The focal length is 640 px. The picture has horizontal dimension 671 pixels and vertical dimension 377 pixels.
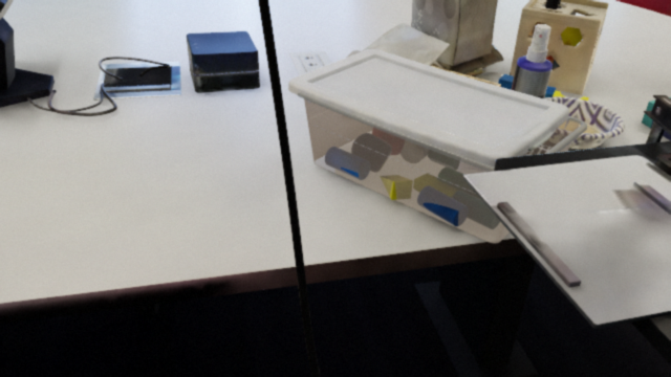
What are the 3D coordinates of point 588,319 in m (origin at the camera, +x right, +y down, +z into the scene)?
(0.182, 0.094, 0.458)

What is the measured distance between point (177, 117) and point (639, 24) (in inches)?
47.53

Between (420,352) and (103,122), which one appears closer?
(103,122)

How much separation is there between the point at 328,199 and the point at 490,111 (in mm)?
241

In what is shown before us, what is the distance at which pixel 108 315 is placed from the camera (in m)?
1.709

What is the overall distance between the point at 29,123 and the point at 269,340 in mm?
875

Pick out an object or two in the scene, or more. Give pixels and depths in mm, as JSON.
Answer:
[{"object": "clear storage box", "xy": [386, 153], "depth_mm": 820}, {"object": "spray bottle", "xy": [527, 65], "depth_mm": 929}, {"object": "flat white board", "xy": [627, 207], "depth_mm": 584}]

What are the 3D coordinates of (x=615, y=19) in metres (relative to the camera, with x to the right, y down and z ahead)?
(0.721, -0.435, 1.644)

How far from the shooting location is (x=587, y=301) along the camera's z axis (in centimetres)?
47.2

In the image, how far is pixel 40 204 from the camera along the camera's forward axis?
816 mm

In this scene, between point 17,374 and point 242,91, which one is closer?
point 242,91

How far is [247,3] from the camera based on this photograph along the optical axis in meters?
1.624

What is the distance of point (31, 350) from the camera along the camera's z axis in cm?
159.4

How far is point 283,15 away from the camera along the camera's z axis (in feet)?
5.096

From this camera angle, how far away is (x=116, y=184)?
34.01 inches

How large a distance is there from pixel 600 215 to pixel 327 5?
1203 mm

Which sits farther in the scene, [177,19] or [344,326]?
[344,326]

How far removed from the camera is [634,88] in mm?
1242
